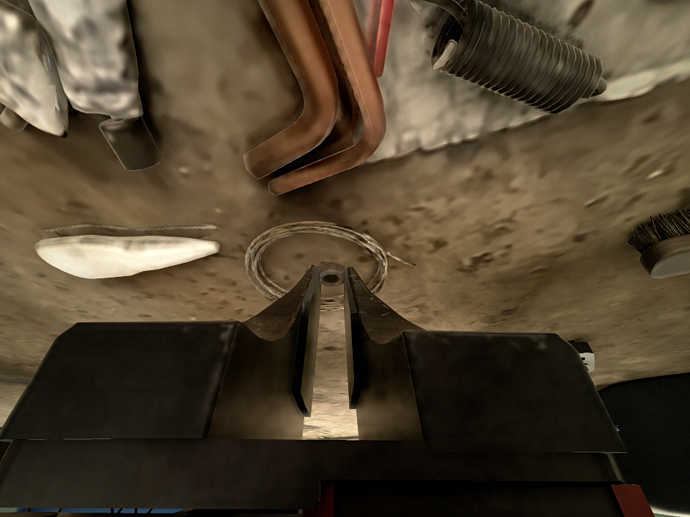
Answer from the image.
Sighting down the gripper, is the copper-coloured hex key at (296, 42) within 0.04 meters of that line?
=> no
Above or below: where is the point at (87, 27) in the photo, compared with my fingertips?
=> above
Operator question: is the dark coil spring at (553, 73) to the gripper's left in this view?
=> no
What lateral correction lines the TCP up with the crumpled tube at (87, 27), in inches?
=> left: 2.6 inches
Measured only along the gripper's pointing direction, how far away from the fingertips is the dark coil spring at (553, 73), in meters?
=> approximately 0.007 meters
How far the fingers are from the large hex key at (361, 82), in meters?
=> approximately 0.081 meters
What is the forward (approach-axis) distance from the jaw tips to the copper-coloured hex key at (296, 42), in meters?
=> approximately 0.014 meters
